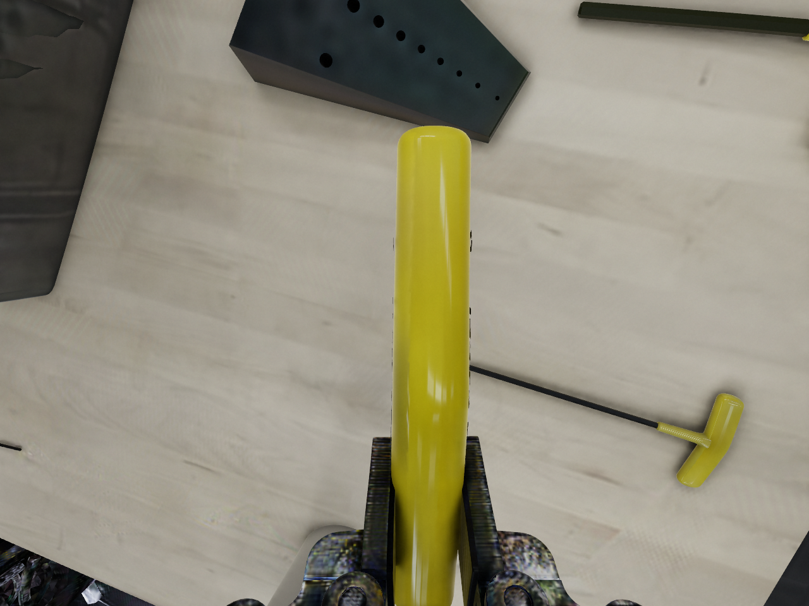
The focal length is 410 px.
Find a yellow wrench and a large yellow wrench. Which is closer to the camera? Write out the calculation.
Yellow wrench: pixel (615, 14), depth ≈ 26.9 cm
Large yellow wrench: pixel (430, 189), depth ≈ 8.9 cm
Depths: 8.9 < 26.9
Answer: large yellow wrench
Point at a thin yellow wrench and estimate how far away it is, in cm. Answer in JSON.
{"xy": [707, 456], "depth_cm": 31.6}
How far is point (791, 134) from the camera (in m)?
0.270
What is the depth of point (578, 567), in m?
0.376
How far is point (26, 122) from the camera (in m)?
0.303
